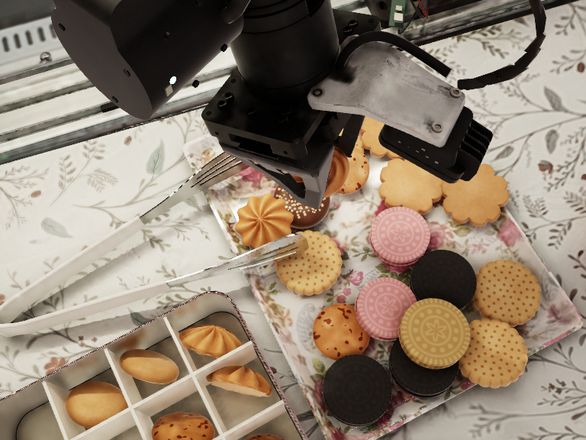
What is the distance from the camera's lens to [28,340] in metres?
0.499

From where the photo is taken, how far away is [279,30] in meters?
0.314

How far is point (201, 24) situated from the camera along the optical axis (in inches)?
10.50

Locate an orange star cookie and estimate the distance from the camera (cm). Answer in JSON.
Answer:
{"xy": [260, 224], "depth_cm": 50.5}

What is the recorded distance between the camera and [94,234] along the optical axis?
532mm

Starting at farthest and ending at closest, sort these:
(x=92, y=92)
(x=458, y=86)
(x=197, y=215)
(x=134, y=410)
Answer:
(x=92, y=92), (x=197, y=215), (x=134, y=410), (x=458, y=86)

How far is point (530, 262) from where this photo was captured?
1.661 ft

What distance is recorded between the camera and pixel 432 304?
47.3 centimetres

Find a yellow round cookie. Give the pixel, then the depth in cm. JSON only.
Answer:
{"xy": [313, 273], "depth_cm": 50.1}

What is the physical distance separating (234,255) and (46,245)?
0.510ft

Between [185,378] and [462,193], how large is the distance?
0.258 m

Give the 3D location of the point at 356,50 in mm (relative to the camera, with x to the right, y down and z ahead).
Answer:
(35, -92, 355)

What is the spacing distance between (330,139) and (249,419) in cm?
19.0

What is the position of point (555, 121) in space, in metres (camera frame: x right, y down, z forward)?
(0.226, -0.084, 0.563)

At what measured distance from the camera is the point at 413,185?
0.530 meters

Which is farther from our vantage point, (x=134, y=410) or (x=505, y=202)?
(x=505, y=202)

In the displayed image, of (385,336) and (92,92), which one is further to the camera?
(92,92)

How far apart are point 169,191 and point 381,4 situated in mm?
263

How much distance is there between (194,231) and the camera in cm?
53.1
